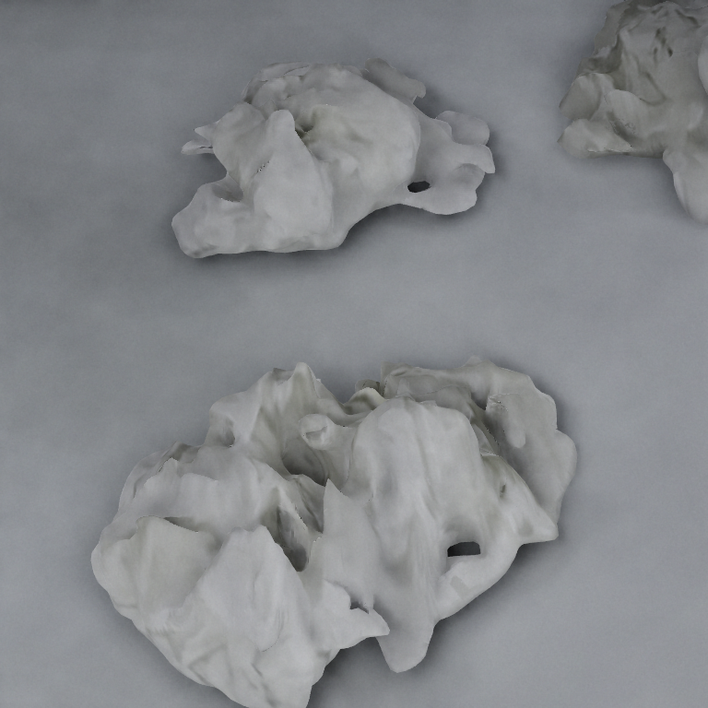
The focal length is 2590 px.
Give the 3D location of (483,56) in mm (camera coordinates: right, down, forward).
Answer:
(33, -75, 657)

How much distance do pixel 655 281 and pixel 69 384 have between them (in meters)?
0.14

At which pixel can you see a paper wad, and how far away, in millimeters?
(300, 189), 585 millimeters

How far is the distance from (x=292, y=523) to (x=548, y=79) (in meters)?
0.17

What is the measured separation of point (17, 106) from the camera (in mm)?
652

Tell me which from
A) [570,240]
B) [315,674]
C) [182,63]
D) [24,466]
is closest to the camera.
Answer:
[315,674]

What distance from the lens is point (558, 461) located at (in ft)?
1.85

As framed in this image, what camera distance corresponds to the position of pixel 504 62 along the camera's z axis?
655 millimetres

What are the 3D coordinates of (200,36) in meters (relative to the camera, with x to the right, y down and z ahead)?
(-0.039, -0.082, 0.666)

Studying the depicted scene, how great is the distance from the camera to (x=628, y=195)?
62.1cm

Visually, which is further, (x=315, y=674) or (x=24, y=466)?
(x=24, y=466)

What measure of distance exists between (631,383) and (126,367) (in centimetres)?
11.4

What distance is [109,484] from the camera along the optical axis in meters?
0.57

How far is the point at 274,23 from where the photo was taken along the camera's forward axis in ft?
2.19

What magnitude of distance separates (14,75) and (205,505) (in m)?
0.18

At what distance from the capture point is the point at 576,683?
529mm

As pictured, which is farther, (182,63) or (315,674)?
(182,63)

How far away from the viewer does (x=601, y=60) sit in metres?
0.64
